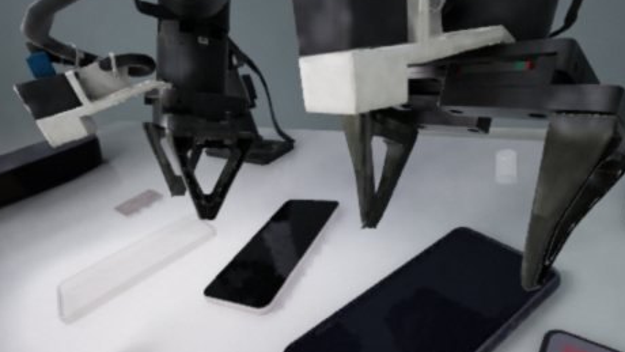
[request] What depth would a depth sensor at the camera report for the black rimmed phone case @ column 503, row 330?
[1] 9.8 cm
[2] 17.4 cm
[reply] [2] 17.4 cm
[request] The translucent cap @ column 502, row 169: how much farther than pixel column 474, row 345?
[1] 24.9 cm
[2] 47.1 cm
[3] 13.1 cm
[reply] [3] 13.1 cm
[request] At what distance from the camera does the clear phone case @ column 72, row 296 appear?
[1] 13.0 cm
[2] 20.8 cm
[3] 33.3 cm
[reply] [3] 33.3 cm
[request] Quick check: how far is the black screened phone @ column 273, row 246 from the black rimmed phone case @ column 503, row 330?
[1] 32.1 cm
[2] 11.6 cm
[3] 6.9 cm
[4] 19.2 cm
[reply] [4] 19.2 cm
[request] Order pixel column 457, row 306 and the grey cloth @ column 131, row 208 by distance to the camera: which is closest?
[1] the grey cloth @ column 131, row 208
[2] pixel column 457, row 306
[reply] [2] pixel column 457, row 306
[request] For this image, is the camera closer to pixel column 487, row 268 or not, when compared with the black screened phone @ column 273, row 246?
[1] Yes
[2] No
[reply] [1] Yes
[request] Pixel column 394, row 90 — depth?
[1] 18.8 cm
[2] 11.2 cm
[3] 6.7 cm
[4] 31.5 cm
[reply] [2] 11.2 cm
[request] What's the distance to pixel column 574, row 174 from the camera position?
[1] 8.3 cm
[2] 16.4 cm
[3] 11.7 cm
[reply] [3] 11.7 cm
